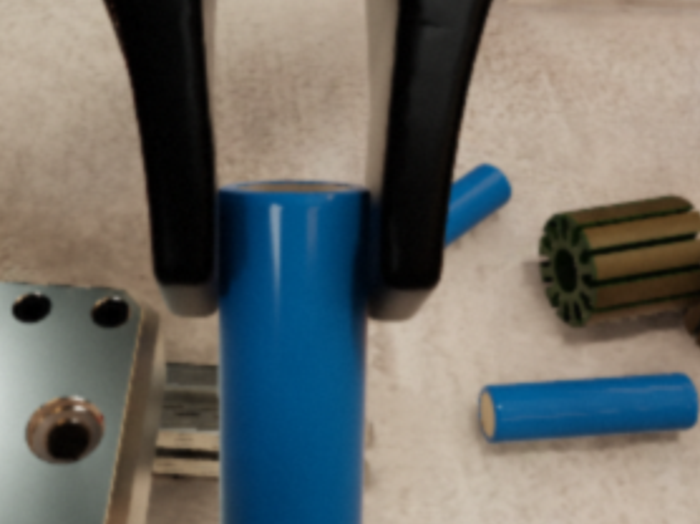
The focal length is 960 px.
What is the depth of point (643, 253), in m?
0.313
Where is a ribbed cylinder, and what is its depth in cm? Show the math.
Pixel: (603, 285)
Opposite edges: (617, 204), (636, 317)
Size in pixels = sqrt((636 - 617)^2 + (317 - 204)^2) = 115 px
True size ≈ 3.8 cm
Depth = focal length * true size / size in pixels = 960 * 3.8 / 115 = 31.7 cm
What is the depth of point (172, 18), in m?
0.105
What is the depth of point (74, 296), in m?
0.262
